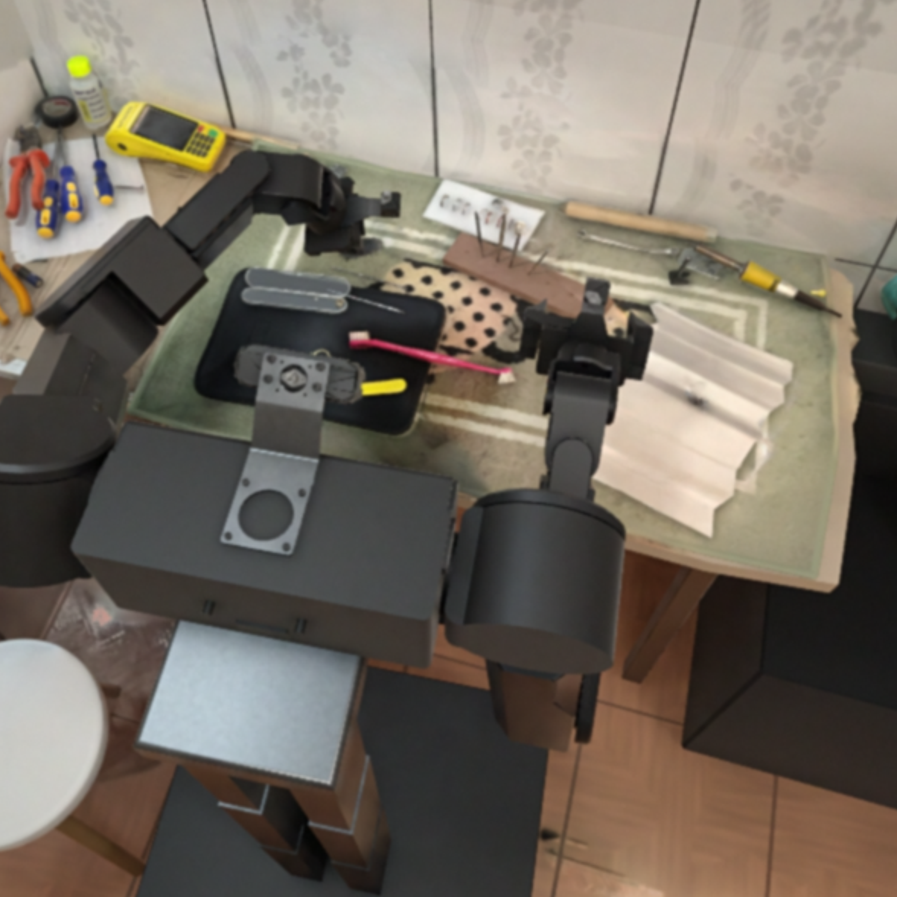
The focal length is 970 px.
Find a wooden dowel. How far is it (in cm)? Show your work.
Pixel: (594, 213)
Edge pixels: (559, 206), (716, 236)
Size in pixels = sqrt((716 - 559)^2 + (236 - 206)^2) = 160 px
Real size ≈ 23.2 cm
Depth = focal length * real size / size in pixels = 970 * 23.2 / 160 = 140.7 cm
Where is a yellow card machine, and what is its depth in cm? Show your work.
Pixel: (157, 122)
Edge pixels: (112, 123), (222, 150)
Size in pixels = sqrt((222 - 112)^2 + (150 - 123)^2) = 113 px
Real size ≈ 17.0 cm
Depth = focal length * real size / size in pixels = 970 * 17.0 / 113 = 145.9 cm
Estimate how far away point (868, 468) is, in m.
1.57
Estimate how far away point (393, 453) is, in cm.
125.6
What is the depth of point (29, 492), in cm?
70.7
